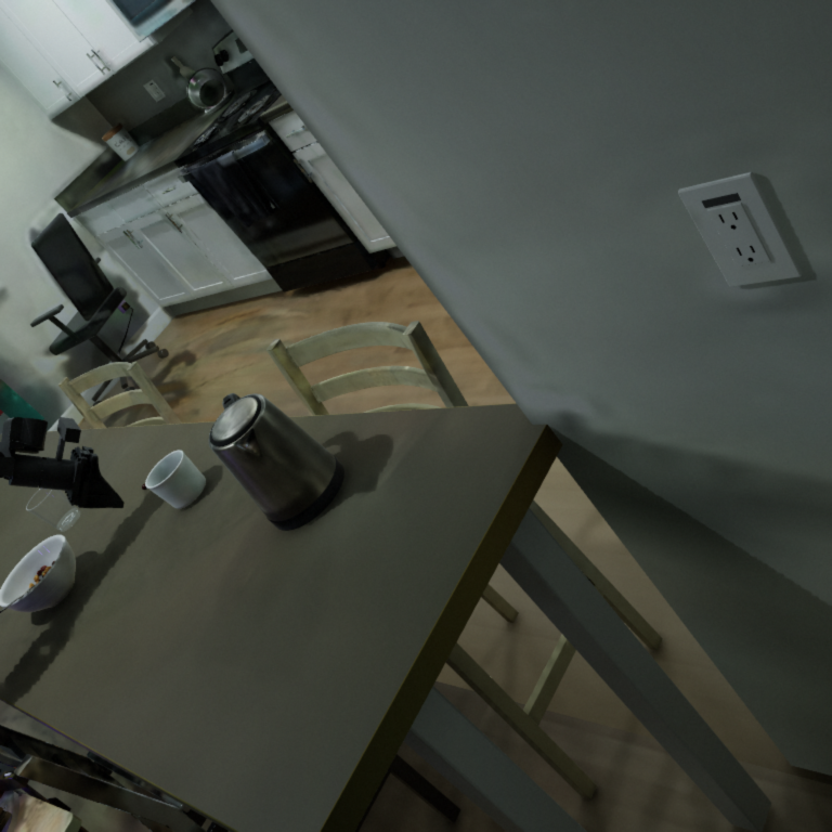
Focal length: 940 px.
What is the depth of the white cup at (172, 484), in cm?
164.0
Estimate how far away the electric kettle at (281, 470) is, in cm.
140.3
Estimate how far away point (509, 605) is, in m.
2.337
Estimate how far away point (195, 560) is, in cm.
154.8
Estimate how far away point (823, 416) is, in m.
0.957
